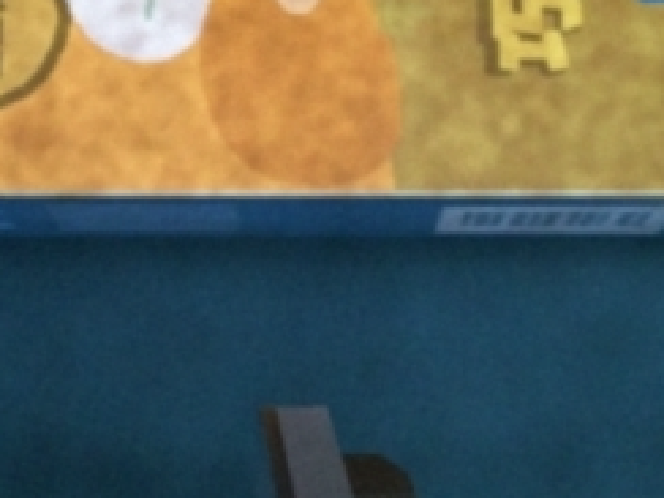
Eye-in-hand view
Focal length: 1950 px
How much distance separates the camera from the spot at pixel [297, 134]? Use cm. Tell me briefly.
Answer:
24.0 cm from the camera.
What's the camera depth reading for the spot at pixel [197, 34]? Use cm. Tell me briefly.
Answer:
Maybe 24.3 cm.
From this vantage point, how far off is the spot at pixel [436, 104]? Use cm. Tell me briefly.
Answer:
Depth: 24.1 cm.
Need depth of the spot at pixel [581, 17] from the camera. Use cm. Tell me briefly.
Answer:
24.3 cm or so.
